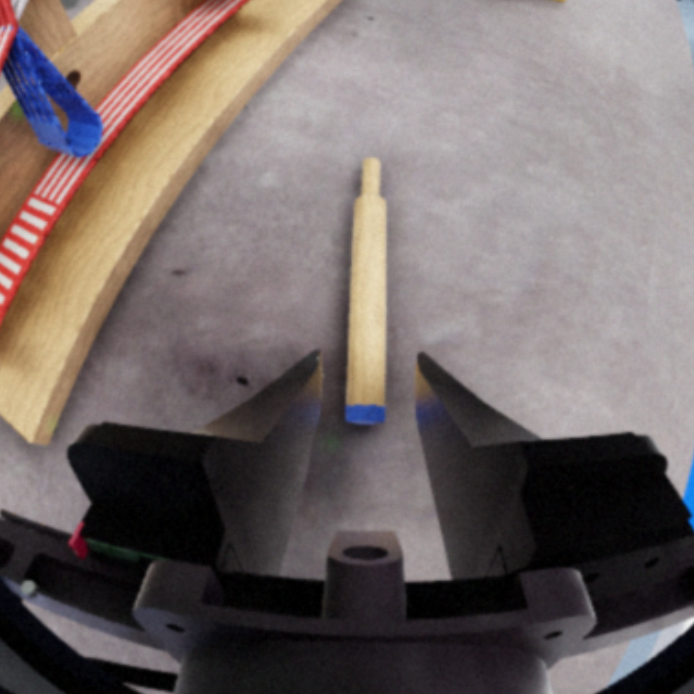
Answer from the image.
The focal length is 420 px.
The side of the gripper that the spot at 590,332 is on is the right.
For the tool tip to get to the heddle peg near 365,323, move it 0.2 cm left, 0.7 cm up and 2.1 cm forward.
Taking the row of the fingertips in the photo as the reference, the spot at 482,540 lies below it.
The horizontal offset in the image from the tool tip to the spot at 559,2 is 15.8 cm right.
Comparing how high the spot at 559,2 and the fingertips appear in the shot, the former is higher.
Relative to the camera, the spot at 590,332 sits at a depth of 17.1 cm.
